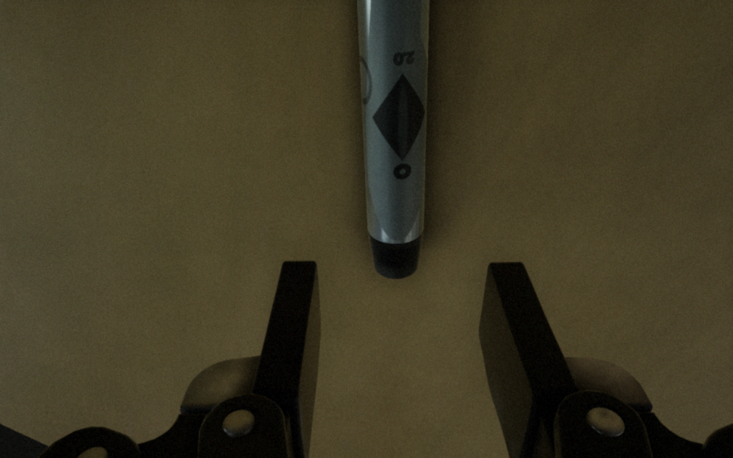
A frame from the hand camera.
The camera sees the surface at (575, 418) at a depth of 7.4 cm.
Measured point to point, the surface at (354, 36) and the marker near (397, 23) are 1.9 cm apart.
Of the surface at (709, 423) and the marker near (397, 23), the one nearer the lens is the marker near (397, 23).
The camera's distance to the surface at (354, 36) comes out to 12.4 cm.
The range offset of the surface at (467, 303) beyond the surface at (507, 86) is 3.8 cm.
